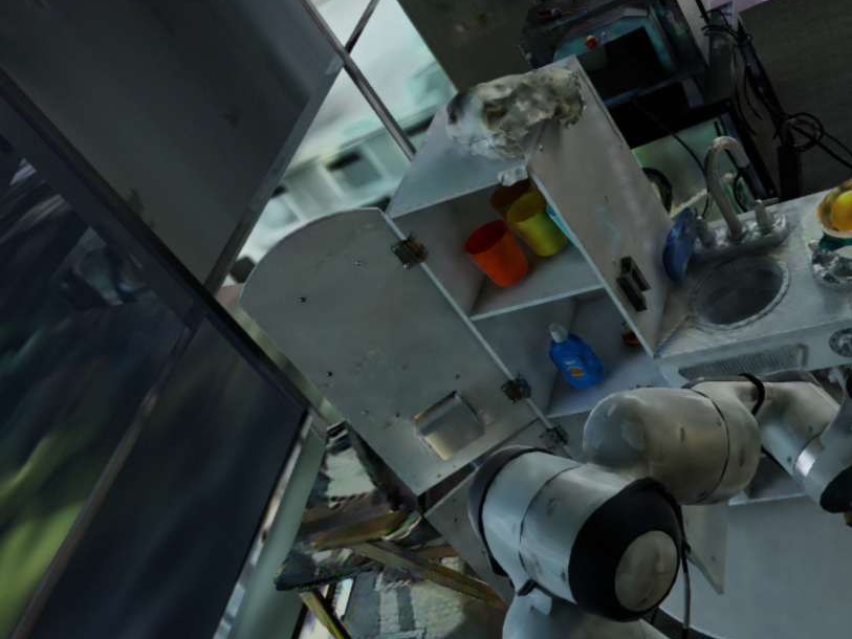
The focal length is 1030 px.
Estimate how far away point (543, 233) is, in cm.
157.7
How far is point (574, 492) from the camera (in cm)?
87.0
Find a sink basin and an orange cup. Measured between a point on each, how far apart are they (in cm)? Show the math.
Sink basin: pixel (756, 280), depth ≈ 162.7 cm
Orange cup: pixel (501, 243), depth ≈ 155.8 cm
Gap across the image ≈ 40.2 cm
Depth gap = 162.7 - 155.8 = 6.9 cm
Straight-line distance = √(gap across the image² + depth gap²) = √(40.2² + 6.9²) = 40.8 cm
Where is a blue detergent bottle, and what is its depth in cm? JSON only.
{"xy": [566, 352], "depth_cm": 167.8}
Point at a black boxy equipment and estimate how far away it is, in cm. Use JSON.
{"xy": [690, 82], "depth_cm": 297.7}
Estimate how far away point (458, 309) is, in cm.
159.5
